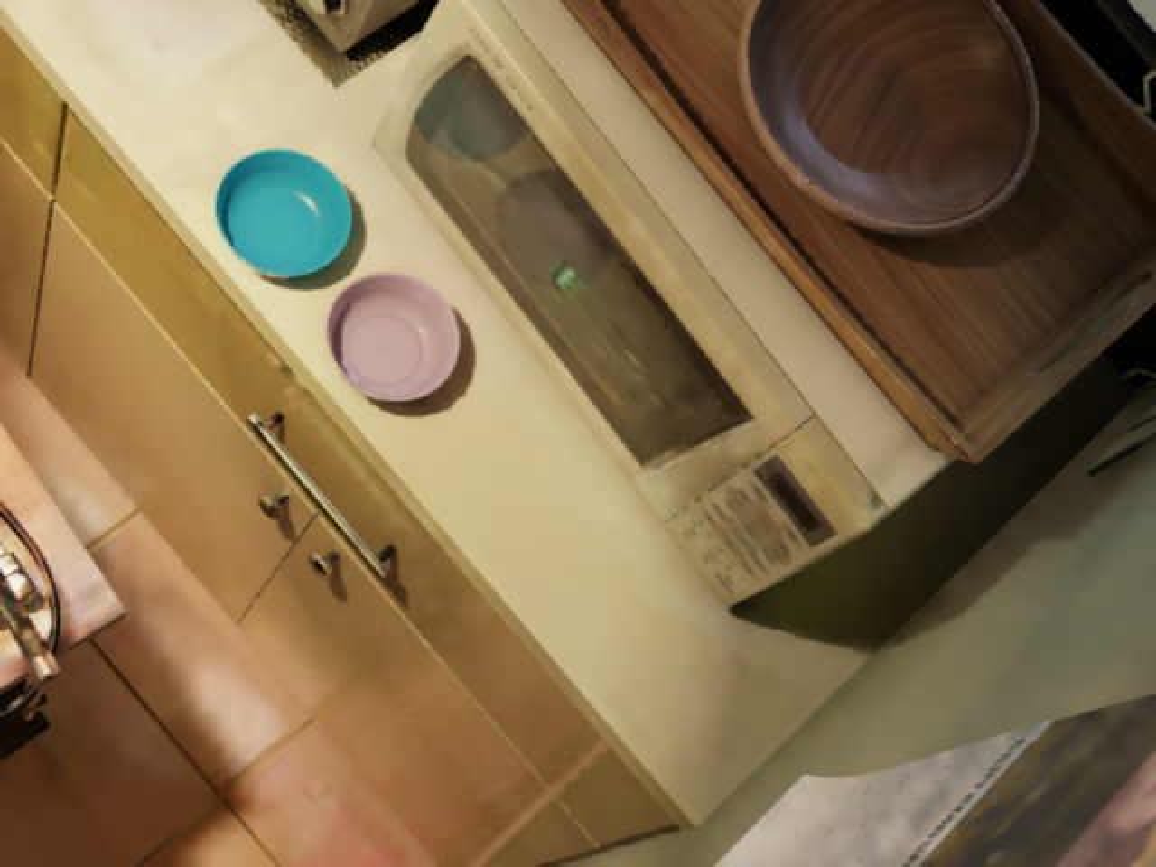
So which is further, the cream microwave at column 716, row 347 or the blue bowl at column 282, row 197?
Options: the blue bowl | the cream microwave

the blue bowl

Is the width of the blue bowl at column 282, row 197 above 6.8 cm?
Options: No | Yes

Yes

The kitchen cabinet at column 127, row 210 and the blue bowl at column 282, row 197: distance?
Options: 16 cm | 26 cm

16 cm

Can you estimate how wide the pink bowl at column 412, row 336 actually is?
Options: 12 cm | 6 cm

12 cm

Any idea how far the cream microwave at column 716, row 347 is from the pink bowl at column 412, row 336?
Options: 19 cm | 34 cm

34 cm

